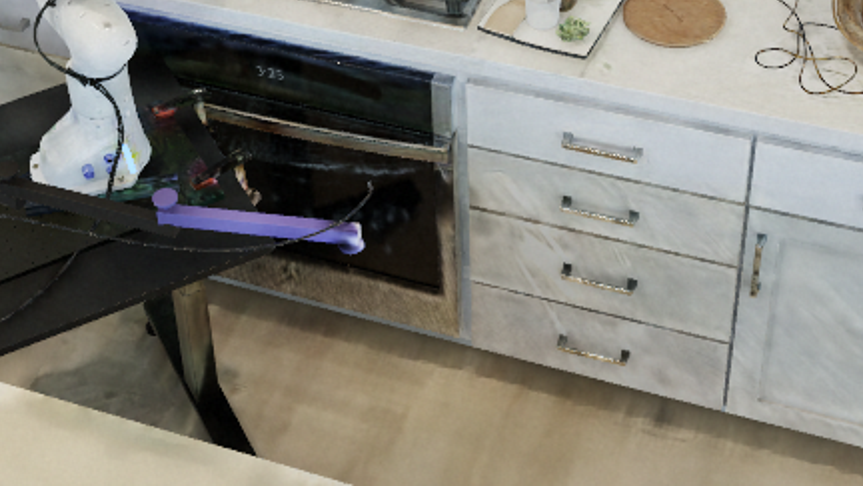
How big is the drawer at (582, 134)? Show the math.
True size ≈ 52.4 cm
Endpoints: (467, 112), (748, 168)
Size in pixels = √((748 − 467)² + (168 − 112)²) = 287 px
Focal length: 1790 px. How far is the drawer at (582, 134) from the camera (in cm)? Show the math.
Depth = focal length × true size ÷ size in pixels = 1790 × 52.4 ÷ 287 = 326.8 cm
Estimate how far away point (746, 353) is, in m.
3.50
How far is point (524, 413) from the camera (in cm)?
382.1
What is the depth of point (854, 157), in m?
3.11
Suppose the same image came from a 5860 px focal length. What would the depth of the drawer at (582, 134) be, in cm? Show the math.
Depth = focal length × true size ÷ size in pixels = 5860 × 52.4 ÷ 287 = 1069.9 cm
